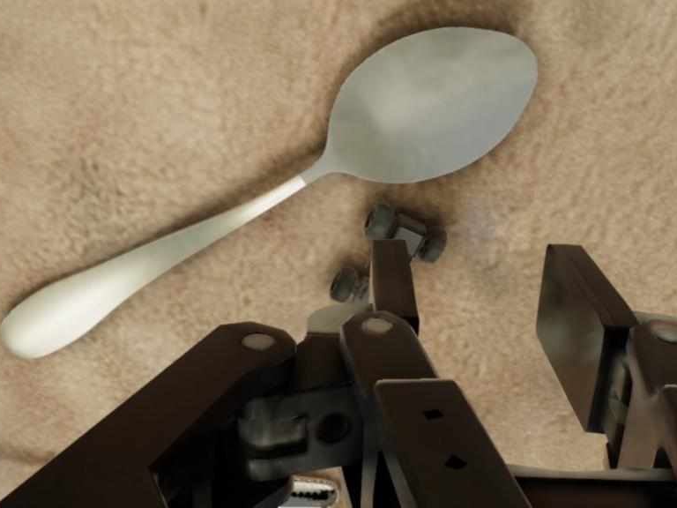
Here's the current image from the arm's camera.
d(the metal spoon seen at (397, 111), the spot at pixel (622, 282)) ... 98 mm
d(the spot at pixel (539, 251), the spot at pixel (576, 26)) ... 73 mm
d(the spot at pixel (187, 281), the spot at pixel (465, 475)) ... 200 mm
